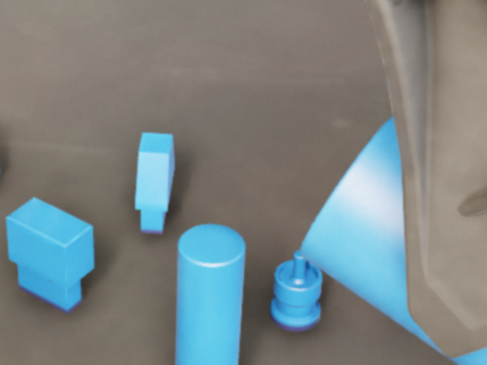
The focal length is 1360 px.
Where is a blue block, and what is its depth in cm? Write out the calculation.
Pixel: (56, 237)
Edge pixels: (6, 233), (87, 273)
Apparent size = √((87 − 6)² + (273 − 233)²) = 90 px
Real size ≈ 2.4 cm
Distance = focal length × real size / apparent size = 1360 × 2.4 / 90 = 36.3 cm
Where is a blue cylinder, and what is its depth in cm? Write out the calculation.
Pixel: (199, 311)
Edge pixels: (176, 319), (240, 320)
Apparent size = √((240 − 176)² + (320 − 319)²) = 64 px
Real size ≈ 1.5 cm
Distance = focal length × real size / apparent size = 1360 × 1.5 / 64 = 31.9 cm
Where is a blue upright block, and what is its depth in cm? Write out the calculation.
Pixel: (151, 188)
Edge pixels: (151, 233), (158, 133)
Apparent size = √((158 − 151)² + (233 − 133)²) = 100 px
Real size ≈ 2.9 cm
Distance = focal length × real size / apparent size = 1360 × 2.9 / 100 = 39.4 cm
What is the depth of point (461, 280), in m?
0.229
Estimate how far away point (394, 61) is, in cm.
19.7
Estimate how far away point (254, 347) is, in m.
0.359
